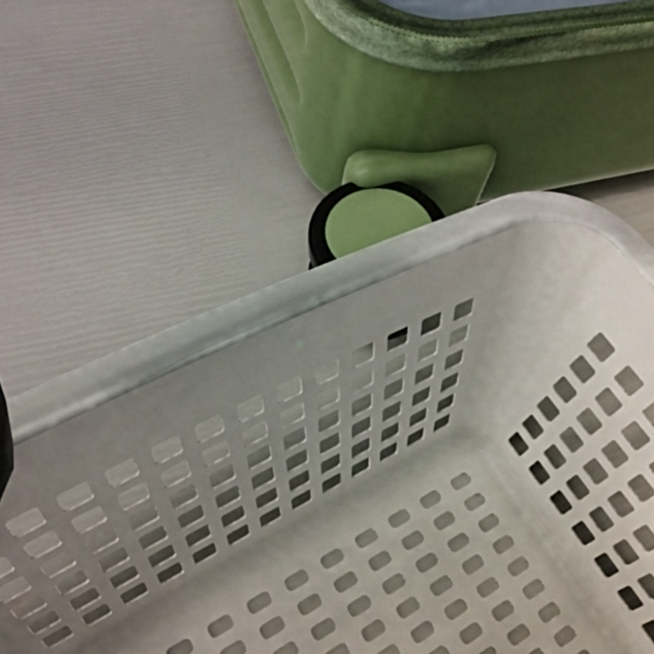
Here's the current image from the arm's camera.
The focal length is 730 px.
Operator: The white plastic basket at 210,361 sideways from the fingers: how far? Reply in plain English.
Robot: Estimate: 43 mm to the left.
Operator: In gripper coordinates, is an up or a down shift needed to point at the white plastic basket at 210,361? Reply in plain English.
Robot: You'd move down.
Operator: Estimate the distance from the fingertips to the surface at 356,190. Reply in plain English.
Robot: It measures 233 mm.
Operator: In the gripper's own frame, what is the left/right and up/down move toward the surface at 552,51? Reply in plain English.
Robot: Move the gripper 68 mm to the right and 24 mm up.
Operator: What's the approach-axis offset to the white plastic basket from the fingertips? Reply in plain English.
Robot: Roughly 112 mm.
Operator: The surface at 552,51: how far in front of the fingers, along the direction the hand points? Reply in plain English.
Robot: 229 mm in the pointing direction.
